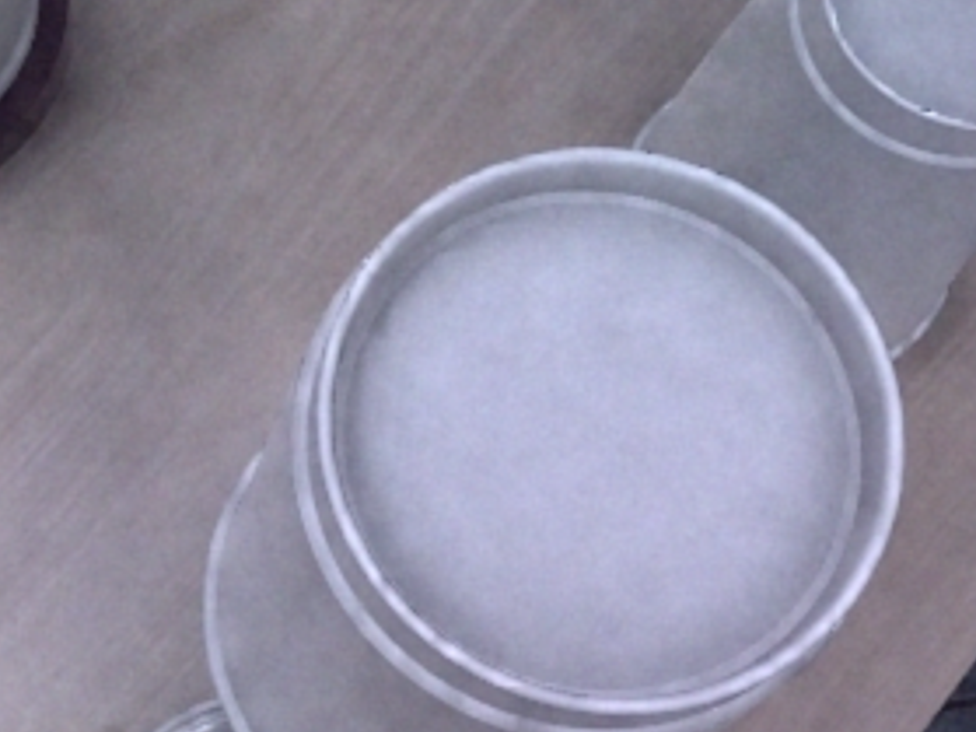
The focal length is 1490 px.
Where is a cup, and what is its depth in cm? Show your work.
Position in the image: (474, 432)
Edges: (332, 300), (744, 712)
Apparent size = √((744 − 332)² + (712 − 300)²) = 583 px
Real size ≈ 5.9 cm
Distance = focal length × real size ÷ apparent size = 1490 × 5.9 ÷ 583 = 15.1 cm
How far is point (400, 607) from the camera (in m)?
0.143
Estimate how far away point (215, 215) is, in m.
0.387
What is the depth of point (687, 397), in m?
0.156
